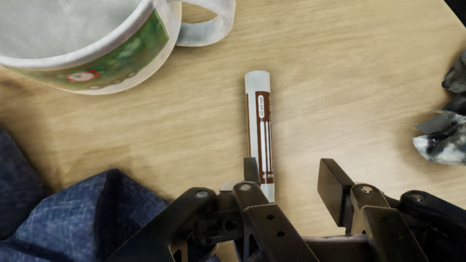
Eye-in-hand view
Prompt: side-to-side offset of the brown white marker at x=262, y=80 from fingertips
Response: Left 1.2 centimeters.

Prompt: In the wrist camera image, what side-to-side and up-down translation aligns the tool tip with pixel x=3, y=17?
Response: Left 17.8 centimeters and up 9.1 centimeters.

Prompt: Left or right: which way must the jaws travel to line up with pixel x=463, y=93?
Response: Right.

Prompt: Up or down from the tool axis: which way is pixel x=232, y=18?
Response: Up.

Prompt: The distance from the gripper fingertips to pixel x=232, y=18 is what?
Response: Approx. 9.6 centimeters.

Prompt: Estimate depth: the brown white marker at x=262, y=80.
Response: Approx. 20.0 centimeters.

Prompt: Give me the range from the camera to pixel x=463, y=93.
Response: Approx. 20.8 centimeters.

